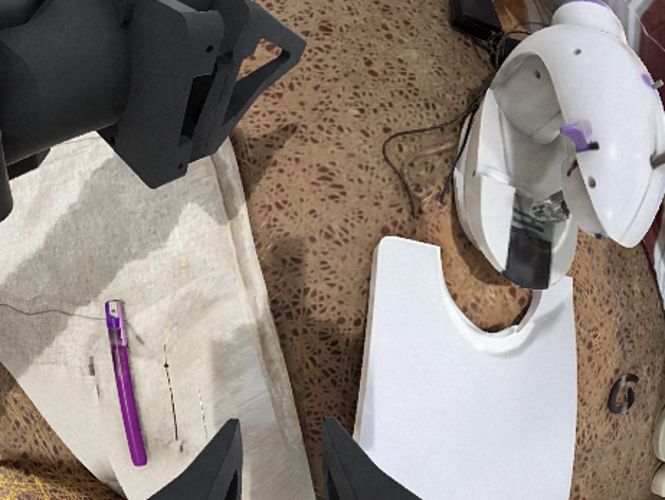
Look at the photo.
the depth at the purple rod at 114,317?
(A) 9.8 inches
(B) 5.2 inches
(A) 9.8 inches
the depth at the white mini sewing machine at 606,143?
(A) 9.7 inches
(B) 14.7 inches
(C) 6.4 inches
(C) 6.4 inches
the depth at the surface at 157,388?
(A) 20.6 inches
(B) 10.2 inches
(B) 10.2 inches
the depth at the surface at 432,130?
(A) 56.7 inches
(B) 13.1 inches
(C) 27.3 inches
(B) 13.1 inches
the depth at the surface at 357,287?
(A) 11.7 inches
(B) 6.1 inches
(A) 11.7 inches
